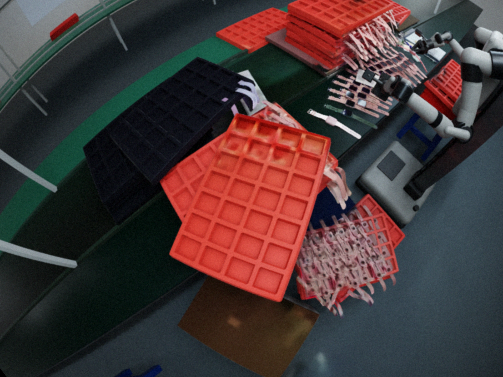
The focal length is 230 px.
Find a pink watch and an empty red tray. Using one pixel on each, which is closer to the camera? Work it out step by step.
Pink watch: at (330, 121), depth ≈ 89.7 cm
Empty red tray: at (263, 190), depth ≈ 65.1 cm
Comparison: 65.1 < 89.7
Answer: empty red tray
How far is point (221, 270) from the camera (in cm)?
54.7
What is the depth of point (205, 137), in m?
0.83
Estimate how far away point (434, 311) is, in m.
1.10
